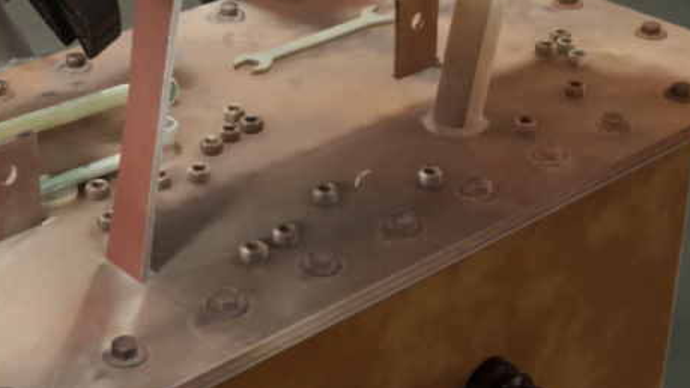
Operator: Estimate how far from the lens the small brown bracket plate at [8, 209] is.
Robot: 0.98 m
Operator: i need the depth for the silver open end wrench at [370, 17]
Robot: 1.28 m
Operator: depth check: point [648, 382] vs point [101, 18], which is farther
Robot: point [648, 382]
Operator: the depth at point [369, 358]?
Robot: 1.05 m
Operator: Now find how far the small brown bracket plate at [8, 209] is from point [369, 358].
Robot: 0.24 m
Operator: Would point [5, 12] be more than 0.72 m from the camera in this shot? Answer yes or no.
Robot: yes
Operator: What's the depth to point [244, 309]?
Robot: 0.92 m
